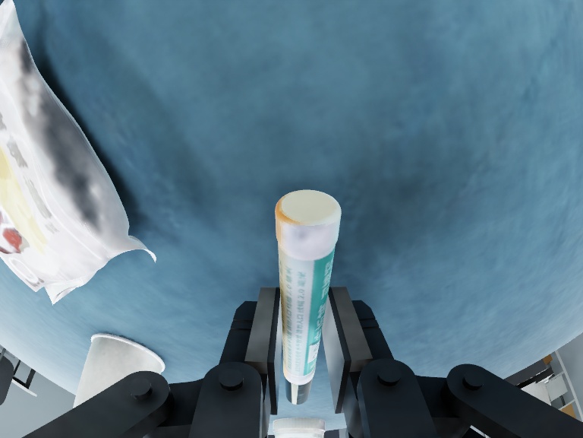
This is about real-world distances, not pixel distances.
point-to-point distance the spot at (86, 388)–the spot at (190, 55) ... 20.6 centimeters.
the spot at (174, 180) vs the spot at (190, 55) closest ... The spot at (190, 55).
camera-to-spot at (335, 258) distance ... 10.6 centimeters.
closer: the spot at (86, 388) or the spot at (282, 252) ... The spot at (282, 252).
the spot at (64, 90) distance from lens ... 6.3 centimeters.
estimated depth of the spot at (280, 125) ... 7.5 centimeters.
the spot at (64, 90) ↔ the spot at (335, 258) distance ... 11.9 centimeters.
